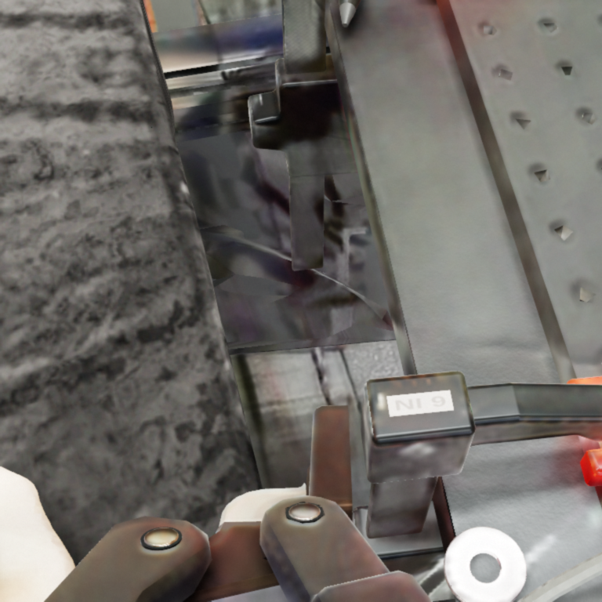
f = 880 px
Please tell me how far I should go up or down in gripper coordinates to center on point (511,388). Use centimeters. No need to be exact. down: 1
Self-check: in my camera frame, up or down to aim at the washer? down
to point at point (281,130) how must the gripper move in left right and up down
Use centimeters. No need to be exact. left: 6, up: 3
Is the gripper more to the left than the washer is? Yes
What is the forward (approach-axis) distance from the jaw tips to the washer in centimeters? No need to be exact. 5
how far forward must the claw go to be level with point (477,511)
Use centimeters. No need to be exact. 7
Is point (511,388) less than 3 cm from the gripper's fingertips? No
